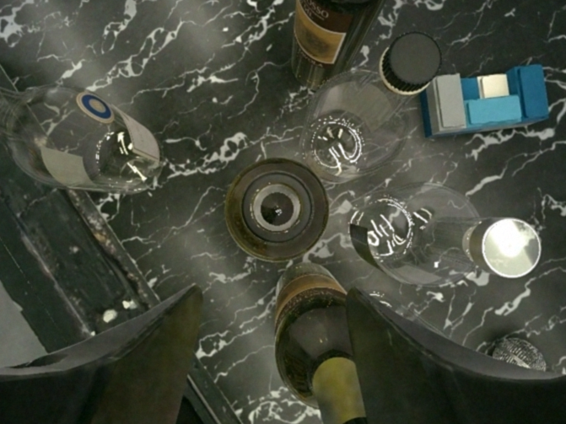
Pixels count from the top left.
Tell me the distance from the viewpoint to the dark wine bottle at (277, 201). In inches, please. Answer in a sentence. In camera coordinates, the dark wine bottle at (277, 201) has a depth of 16 inches.
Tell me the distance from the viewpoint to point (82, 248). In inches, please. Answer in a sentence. In camera coordinates, point (82, 248) has a depth of 17 inches.
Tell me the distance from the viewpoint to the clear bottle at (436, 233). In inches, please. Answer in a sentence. In camera coordinates, the clear bottle at (436, 233) has a depth of 10 inches.
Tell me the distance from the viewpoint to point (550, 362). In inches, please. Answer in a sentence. In camera coordinates, point (550, 362) has a depth of 17 inches.
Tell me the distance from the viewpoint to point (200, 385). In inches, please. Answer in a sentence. In camera coordinates, point (200, 385) has a depth of 17 inches.
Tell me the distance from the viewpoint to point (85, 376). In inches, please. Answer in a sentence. In camera coordinates, point (85, 376) has a depth of 3 inches.
